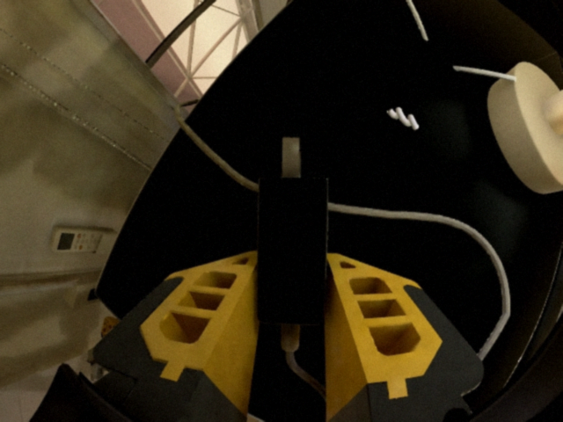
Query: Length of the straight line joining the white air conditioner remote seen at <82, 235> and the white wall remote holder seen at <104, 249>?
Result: 7.7 cm
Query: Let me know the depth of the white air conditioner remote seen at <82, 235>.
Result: 34.6 cm
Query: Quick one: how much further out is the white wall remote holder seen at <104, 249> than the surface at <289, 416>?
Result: 31.5 cm
